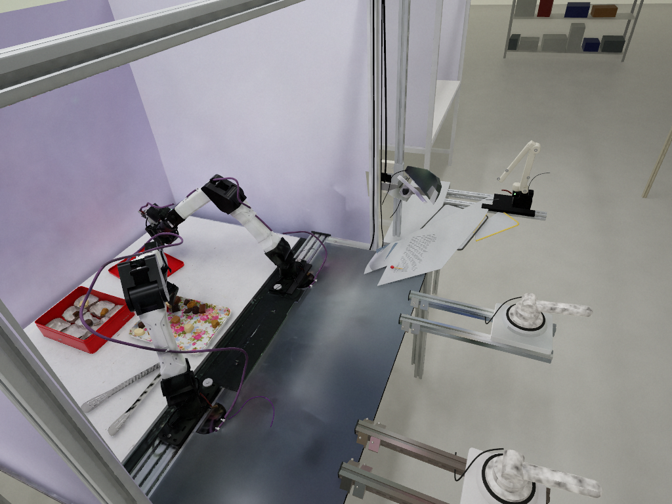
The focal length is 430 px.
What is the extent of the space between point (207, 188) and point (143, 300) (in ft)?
1.692

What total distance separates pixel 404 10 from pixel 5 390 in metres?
1.356

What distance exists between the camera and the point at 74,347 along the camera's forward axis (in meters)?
1.434

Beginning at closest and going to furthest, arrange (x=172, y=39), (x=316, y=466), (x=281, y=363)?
(x=172, y=39)
(x=316, y=466)
(x=281, y=363)

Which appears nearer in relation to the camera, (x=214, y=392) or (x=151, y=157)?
(x=214, y=392)

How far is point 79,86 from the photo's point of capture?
61.27 inches

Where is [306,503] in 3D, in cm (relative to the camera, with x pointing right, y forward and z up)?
(-7.0, 100.9, -59.2)

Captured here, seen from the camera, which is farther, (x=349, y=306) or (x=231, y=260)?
(x=231, y=260)

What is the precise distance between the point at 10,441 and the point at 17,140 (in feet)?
3.229

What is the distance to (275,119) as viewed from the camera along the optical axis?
1.631m

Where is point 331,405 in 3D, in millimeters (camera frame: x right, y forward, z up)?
(-12, 1209, -433)

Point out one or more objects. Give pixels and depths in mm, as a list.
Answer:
- red box (96,341): 1407 mm
- white sheet (382,258): 1697 mm

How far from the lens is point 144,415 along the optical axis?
1.220m

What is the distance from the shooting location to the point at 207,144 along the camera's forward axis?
182.8 centimetres

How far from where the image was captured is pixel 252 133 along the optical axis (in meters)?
1.709

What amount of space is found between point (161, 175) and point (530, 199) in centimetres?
168.7

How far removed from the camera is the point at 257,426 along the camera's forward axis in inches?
46.06

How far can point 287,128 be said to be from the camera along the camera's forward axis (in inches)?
64.36
